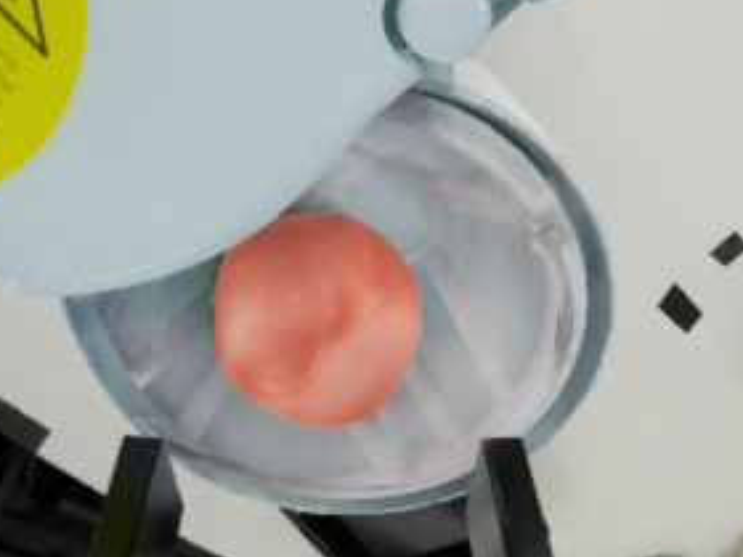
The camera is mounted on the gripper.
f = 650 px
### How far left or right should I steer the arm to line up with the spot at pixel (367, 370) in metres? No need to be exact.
Right by 0.01 m

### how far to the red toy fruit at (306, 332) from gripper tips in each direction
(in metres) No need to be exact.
Left by 0.00 m, up by 0.00 m and forward by 0.03 m

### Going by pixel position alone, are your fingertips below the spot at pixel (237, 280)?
Yes

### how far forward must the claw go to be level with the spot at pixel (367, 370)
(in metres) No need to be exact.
Around 0.03 m

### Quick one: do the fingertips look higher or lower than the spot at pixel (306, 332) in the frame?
Lower

